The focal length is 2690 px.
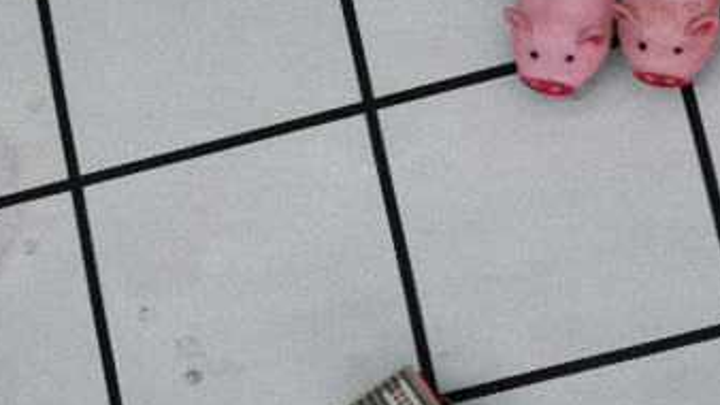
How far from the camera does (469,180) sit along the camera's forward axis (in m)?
0.851

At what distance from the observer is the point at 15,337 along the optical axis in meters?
0.867

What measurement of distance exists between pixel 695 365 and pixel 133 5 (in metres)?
0.222

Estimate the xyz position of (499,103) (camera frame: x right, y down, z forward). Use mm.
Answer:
(44, -32, 856)

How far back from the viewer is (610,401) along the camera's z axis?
82.4 centimetres

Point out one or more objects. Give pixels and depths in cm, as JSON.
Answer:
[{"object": "pink pig toy", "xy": [674, 39], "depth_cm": 82.5}]

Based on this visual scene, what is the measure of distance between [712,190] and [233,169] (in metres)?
0.154

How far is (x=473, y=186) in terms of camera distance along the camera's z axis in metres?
0.850

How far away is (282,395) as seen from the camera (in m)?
0.845

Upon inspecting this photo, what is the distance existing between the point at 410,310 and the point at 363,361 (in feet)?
0.071

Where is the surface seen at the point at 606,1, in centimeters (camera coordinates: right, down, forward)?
(7.7, -6.3, 83.7)

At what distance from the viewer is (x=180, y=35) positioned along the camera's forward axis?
0.884 metres

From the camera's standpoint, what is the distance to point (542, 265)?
2.754ft

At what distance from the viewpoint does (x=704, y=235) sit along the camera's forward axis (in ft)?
2.728

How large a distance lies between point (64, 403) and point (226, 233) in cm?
7.5
